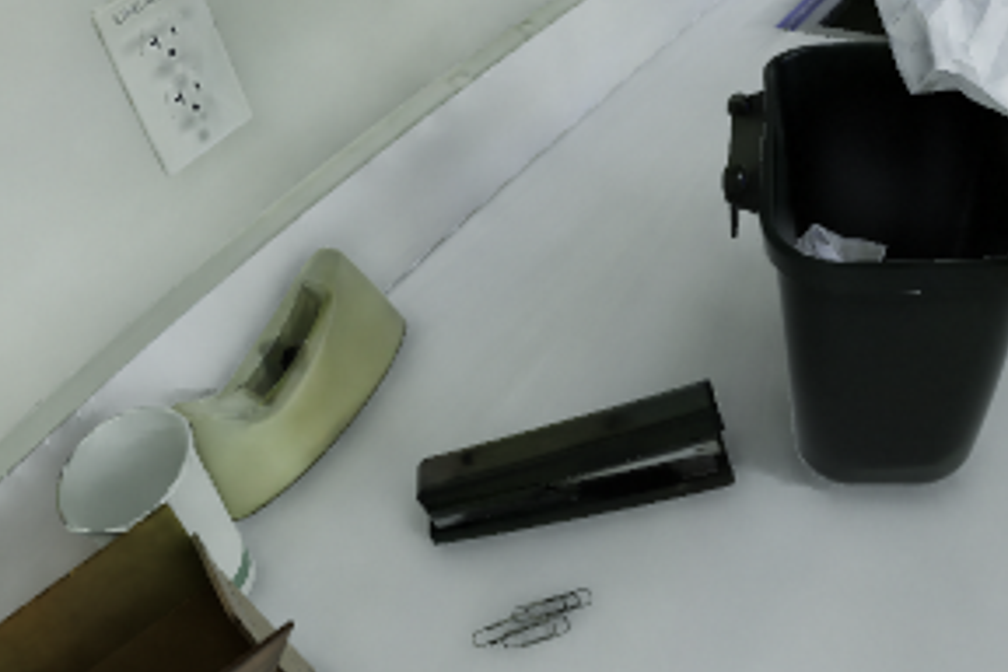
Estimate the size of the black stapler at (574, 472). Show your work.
True size ~ 15.8 cm
Edges: (427, 514), (720, 431)
Size in the image = sqrt((720 - 427)**2 + (514 - 431)**2) = 305 px
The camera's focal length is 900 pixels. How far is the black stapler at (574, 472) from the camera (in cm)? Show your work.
Depth = focal length * true size / size in the image = 900 * 15.8 / 305 = 46.6 cm
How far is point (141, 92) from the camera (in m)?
0.471
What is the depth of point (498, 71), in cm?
68.2
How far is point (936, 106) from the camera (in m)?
0.478
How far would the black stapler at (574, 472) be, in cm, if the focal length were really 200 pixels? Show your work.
Depth = focal length * true size / size in the image = 200 * 15.8 / 305 = 10.4 cm
